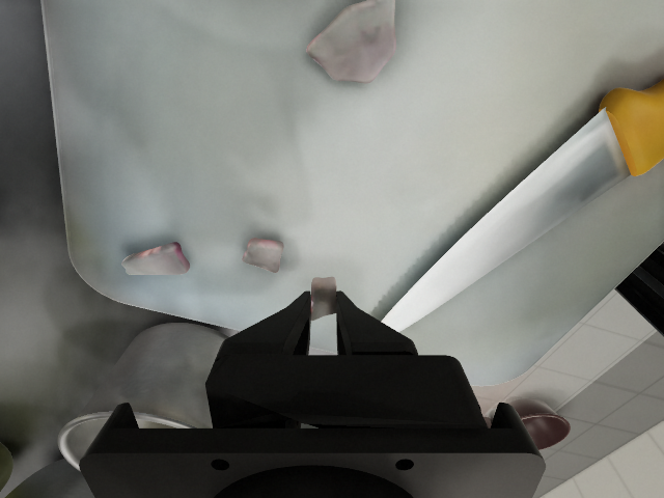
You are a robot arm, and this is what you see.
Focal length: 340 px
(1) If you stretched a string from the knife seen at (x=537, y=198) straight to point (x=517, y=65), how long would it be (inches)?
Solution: Measured point to point, the knife seen at (x=537, y=198) and point (x=517, y=65) are 2.6 inches apart.
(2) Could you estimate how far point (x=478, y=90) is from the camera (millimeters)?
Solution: Along the camera's viewing axis, point (x=478, y=90) is 160 millimeters out.
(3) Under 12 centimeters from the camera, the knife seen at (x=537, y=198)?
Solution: No.
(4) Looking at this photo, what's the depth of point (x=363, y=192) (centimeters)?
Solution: The camera is separated from point (x=363, y=192) by 18.9 centimeters.
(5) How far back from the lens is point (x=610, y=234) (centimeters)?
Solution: The camera sees point (x=610, y=234) at a depth of 20.2 centimeters.
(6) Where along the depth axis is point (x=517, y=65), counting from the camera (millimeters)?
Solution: Seen from the camera, point (x=517, y=65) lies at a depth of 154 millimeters.
